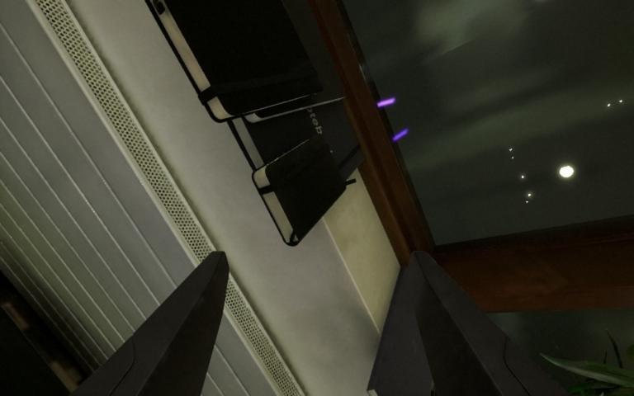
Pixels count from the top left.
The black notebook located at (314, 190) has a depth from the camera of 0.277 m.
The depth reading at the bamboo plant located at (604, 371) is 0.383 m.
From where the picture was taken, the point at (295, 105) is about 0.294 m away.
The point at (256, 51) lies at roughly 0.238 m from the camera.
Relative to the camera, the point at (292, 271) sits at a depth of 0.402 m.
